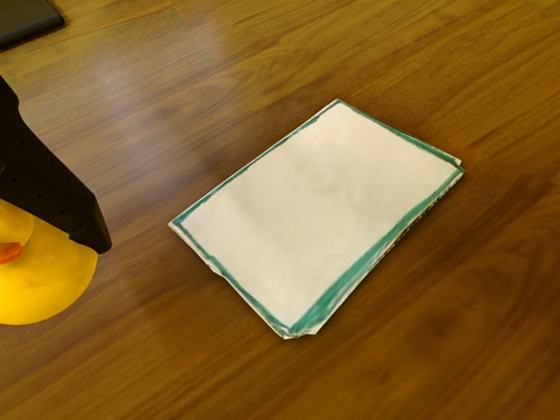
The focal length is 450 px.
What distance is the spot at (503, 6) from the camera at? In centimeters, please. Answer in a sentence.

The depth of the spot at (503, 6) is 38.5 cm.

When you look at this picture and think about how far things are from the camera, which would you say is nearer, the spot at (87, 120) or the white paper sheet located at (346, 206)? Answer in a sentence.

Comparing how far the spot at (87, 120) and the white paper sheet located at (346, 206) are from the camera, the nearer is the white paper sheet located at (346, 206).

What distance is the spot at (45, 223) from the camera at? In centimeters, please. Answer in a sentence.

From the viewpoint of this photo, the spot at (45, 223) is 16.9 cm away.

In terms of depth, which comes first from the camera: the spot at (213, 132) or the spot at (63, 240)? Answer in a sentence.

Of the spot at (213, 132) and the spot at (63, 240), the camera is closer to the spot at (63, 240).

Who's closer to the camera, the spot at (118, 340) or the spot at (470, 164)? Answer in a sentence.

The nearer to the camera, of the spot at (118, 340) and the spot at (470, 164), is the spot at (118, 340).

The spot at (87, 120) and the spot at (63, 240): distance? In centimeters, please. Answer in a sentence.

The spot at (87, 120) and the spot at (63, 240) sit about 19.2 cm from each other.

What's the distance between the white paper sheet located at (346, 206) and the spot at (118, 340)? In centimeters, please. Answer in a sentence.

The distance separating the white paper sheet located at (346, 206) and the spot at (118, 340) is roughly 14.1 cm.

